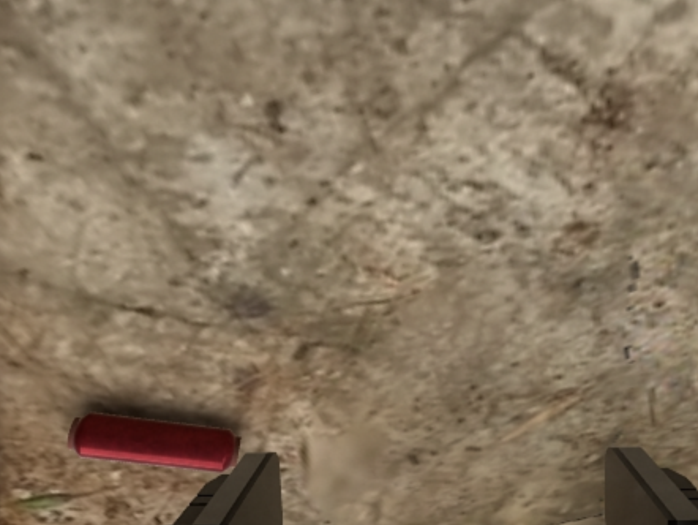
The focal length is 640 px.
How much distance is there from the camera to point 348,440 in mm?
243

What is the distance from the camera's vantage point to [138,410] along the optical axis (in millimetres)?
232

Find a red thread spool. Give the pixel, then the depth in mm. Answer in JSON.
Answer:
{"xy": [98, 445], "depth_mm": 219}

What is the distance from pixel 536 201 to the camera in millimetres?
190

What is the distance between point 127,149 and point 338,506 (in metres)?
0.17

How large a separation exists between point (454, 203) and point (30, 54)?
11.8 centimetres

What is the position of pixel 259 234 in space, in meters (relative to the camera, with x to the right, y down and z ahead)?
(-0.025, -0.008, 0.195)

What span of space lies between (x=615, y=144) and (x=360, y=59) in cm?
7.7

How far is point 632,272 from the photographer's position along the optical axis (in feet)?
0.67

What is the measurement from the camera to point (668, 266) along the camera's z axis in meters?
0.20

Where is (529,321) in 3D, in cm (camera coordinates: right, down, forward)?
(6.4, 2.1, 21.4)

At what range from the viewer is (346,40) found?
0.17m

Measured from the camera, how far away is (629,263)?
0.20 metres

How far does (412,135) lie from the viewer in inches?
7.05
